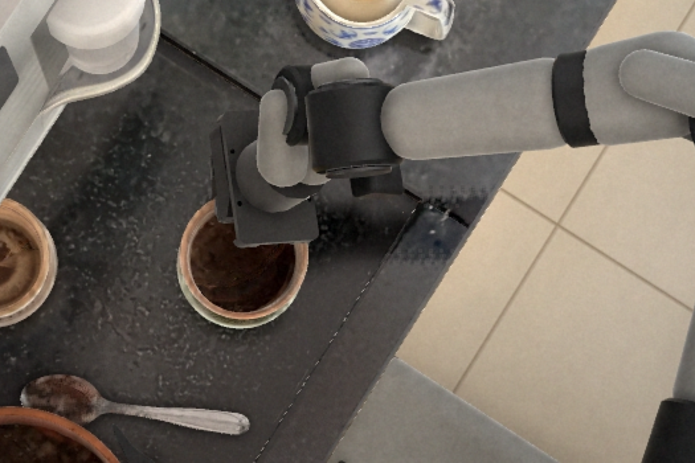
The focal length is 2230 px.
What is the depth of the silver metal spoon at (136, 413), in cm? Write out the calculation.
Physical span ≈ 16.4 cm
Opposite edges: (24, 388), (216, 432)
Span in the image = √((216 − 24)² + (432 − 388)²) = 197 px
Depth = focal length × physical span / span in the image = 2230 × 16.4 / 197 = 185.6 cm
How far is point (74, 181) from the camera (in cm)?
188.3
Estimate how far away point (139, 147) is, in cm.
189.1
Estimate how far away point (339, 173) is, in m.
1.519
